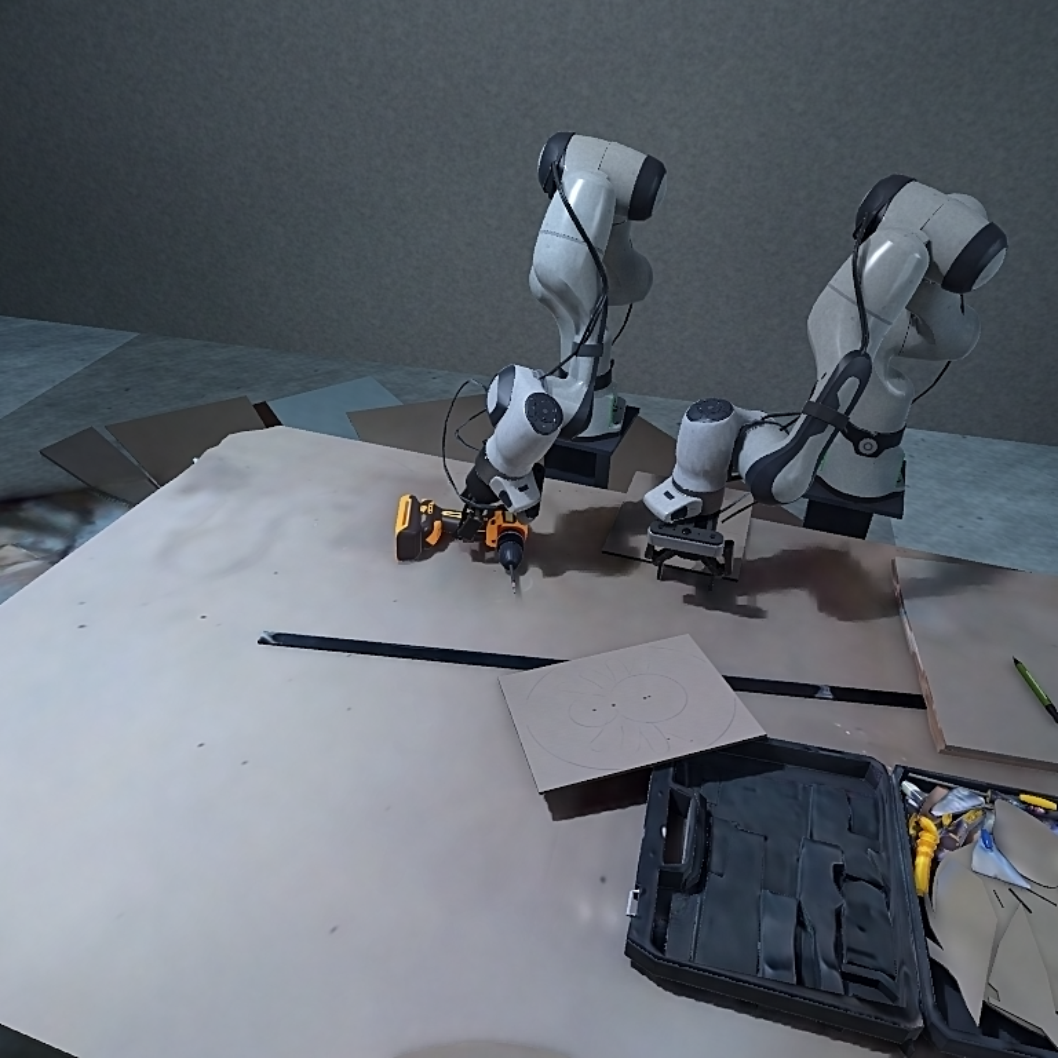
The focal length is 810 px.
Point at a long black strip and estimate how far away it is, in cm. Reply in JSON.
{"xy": [380, 648], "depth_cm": 130.3}
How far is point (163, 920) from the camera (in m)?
0.941
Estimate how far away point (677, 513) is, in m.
1.302
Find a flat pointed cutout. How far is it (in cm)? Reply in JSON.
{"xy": [967, 959], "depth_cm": 87.4}
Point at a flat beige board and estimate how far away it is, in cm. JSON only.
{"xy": [668, 712], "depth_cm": 114.6}
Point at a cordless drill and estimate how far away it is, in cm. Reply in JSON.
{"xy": [419, 532], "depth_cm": 146.8}
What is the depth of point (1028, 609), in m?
1.391
